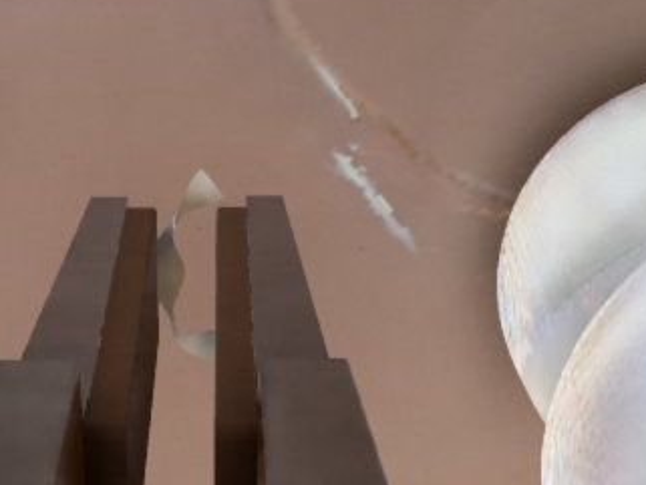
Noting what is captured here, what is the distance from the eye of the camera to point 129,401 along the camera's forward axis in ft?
0.314

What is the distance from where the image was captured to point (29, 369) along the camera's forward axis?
0.287 ft

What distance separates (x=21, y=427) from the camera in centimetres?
8.0

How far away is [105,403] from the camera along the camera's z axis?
0.312 ft

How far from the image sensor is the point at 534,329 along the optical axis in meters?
0.185

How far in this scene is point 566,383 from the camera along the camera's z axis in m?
0.151

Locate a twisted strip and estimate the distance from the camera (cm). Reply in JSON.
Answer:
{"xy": [170, 264], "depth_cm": 13.5}

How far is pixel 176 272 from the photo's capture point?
0.136 m
